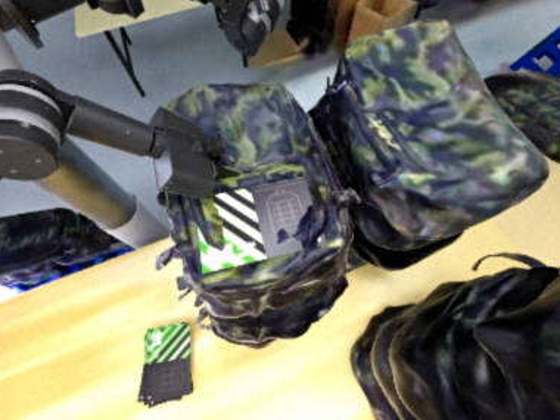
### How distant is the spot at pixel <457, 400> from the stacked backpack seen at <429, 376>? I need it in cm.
4.4

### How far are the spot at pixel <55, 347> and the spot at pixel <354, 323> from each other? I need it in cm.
102.9

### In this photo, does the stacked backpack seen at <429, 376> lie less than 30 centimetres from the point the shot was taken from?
no

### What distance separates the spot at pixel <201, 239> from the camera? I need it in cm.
39.5

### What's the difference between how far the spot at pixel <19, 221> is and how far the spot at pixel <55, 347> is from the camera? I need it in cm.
49.6

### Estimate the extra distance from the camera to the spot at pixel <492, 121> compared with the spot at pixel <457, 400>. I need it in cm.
9.9

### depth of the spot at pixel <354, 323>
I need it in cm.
85.5

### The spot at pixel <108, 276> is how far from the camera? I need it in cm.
92.8

